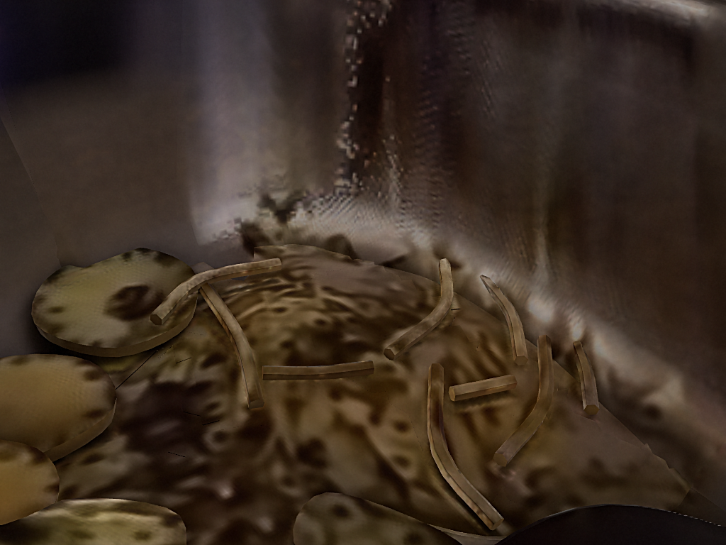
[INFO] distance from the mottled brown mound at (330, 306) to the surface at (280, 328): 1 inch
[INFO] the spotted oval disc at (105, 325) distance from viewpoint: 11 inches
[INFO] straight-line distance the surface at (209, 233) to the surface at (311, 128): 3 inches
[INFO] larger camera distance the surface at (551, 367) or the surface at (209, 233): The surface at (209, 233)
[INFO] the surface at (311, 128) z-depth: 13 inches
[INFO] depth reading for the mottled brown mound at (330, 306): 12 inches
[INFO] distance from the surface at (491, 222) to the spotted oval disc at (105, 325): 7 inches
